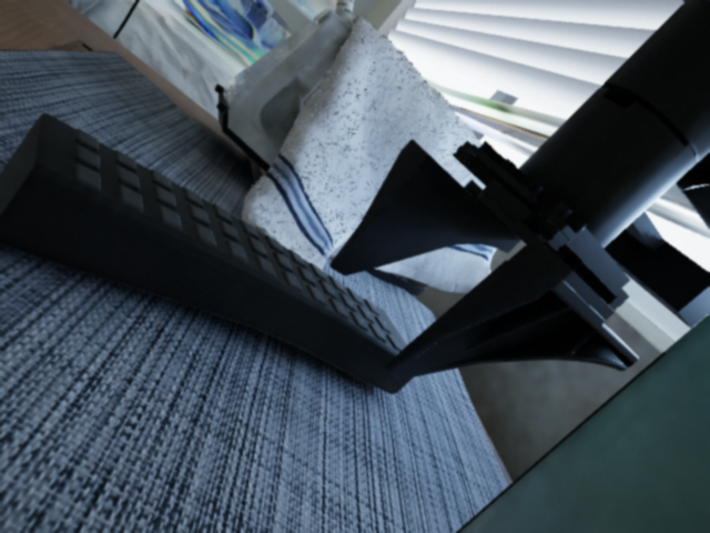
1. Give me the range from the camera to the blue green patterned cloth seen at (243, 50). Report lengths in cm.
~113.3 centimetres
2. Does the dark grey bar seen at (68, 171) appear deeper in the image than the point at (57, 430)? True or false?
true
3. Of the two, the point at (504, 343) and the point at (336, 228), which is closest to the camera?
the point at (504, 343)
